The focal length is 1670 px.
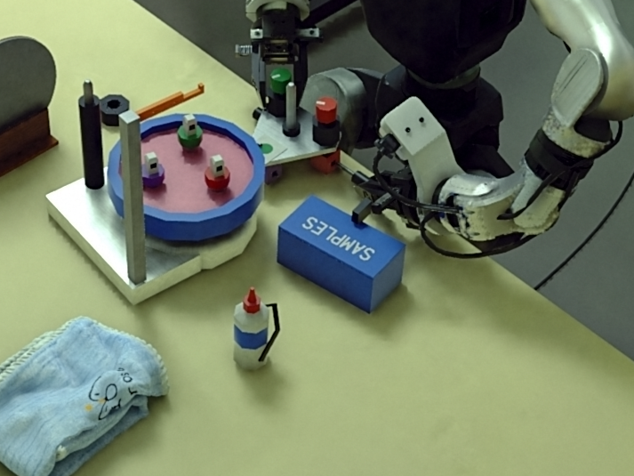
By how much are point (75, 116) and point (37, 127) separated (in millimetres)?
64

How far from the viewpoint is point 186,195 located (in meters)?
1.672

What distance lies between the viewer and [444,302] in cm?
168.1

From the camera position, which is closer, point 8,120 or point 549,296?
point 8,120

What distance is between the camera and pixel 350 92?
80.49 inches

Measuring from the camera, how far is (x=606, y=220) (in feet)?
9.454

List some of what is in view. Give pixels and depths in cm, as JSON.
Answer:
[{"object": "metal stand", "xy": [78, 212], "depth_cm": 171.5}, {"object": "bottle", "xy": [251, 339], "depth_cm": 157.7}, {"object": "box", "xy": [369, 265], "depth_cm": 163.9}, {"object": "blue folded towel", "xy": [78, 402], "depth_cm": 150.3}, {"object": "triangular plate assembly", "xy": [284, 124], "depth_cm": 178.9}]

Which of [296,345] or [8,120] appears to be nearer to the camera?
[296,345]

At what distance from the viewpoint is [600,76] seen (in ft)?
5.043

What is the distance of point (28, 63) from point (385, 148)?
0.398 metres

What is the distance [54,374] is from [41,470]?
103mm

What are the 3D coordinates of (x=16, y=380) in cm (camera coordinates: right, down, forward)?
(-27.6, 13.1, 152.3)

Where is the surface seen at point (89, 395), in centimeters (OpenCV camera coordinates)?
(-20.7, 14.3, 150.9)

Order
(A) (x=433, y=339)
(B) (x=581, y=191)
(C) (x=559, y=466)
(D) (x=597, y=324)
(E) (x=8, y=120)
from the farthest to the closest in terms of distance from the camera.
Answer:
(B) (x=581, y=191) → (D) (x=597, y=324) → (E) (x=8, y=120) → (A) (x=433, y=339) → (C) (x=559, y=466)

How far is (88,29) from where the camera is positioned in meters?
1.963

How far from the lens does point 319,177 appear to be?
1802 mm

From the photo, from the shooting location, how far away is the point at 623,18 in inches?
129.17

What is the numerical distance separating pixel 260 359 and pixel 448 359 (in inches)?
7.26
